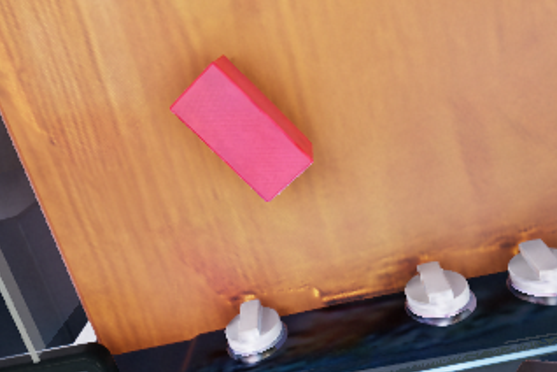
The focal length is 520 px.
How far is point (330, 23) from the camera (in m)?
0.233
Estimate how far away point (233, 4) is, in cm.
23.5
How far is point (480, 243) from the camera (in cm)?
25.6
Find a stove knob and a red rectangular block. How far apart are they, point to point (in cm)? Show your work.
Stove knob: pixel (242, 336), depth ≈ 25.0 cm
Red rectangular block: pixel (267, 148), depth ≈ 22.3 cm
Offset in the image plane ≈ 9.1 cm
Depth offset = 25.0 - 22.3 = 2.7 cm
Straight-line distance = √(offset in the image plane² + depth offset²) = √(9.1² + 2.7²) = 9.5 cm
